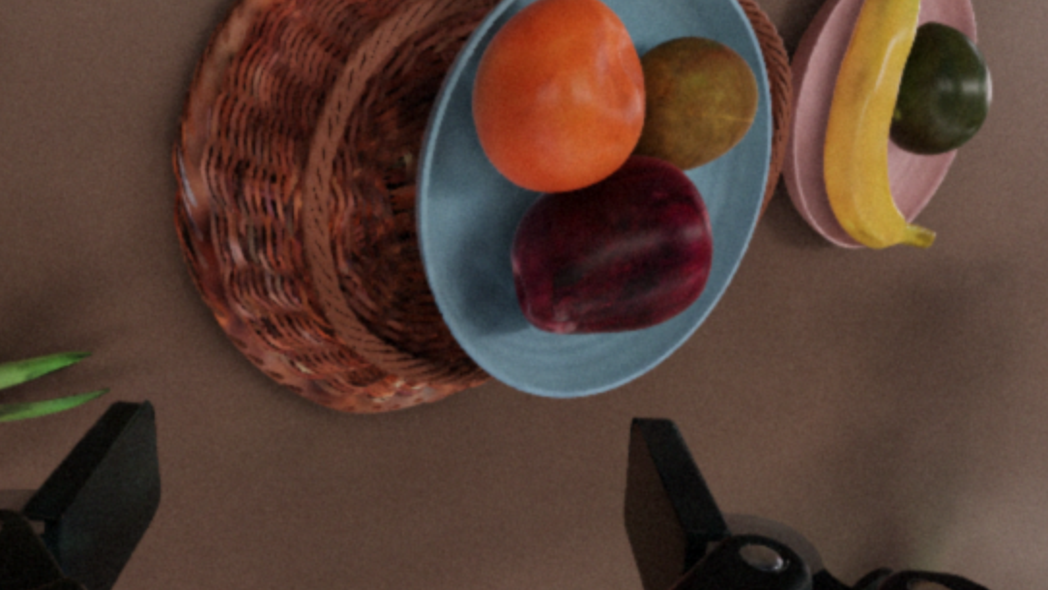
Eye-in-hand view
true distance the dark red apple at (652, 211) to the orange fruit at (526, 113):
0.066 metres
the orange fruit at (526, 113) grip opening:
0.071 metres
